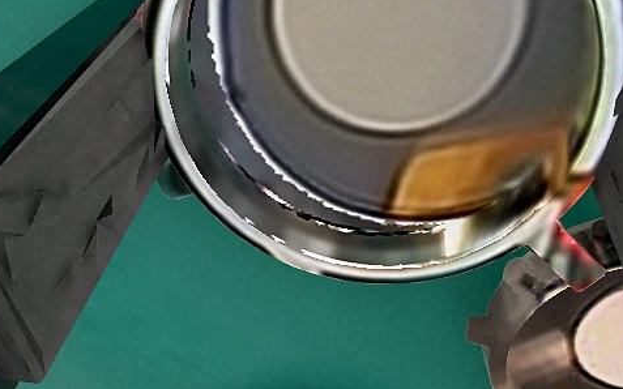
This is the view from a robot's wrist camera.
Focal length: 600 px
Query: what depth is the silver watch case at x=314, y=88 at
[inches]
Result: About 2.6 inches
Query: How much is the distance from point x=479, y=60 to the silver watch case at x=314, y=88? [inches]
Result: About 0.7 inches
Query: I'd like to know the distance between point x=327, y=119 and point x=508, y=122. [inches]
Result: About 0.8 inches
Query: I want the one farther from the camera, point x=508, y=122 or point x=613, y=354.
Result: Point x=613, y=354
